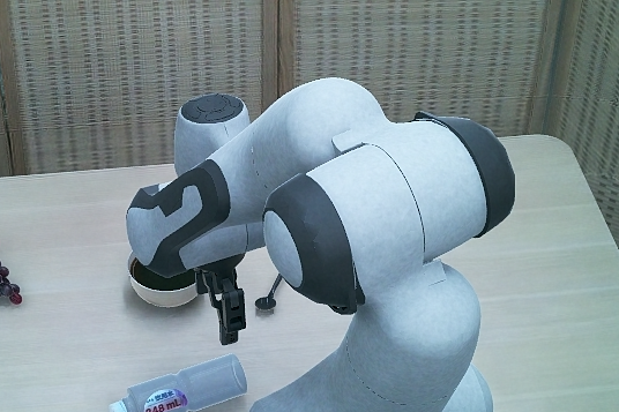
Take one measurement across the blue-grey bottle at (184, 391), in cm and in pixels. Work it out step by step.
Physical size ≈ 16.2 cm
Edge pixels: (127, 410), (244, 372)
Size in pixels = √((244 - 127)² + (410 - 372)²) = 123 px
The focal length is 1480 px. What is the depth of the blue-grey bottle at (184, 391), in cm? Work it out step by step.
Depth = focal length · physical size / size in pixels = 1480 · 16.2 / 123 = 194.9 cm
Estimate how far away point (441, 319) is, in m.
1.208
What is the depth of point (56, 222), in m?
2.230
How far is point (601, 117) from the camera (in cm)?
267.2
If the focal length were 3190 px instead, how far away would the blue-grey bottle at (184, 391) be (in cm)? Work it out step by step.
Depth = focal length · physical size / size in pixels = 3190 · 16.2 / 123 = 420.1 cm
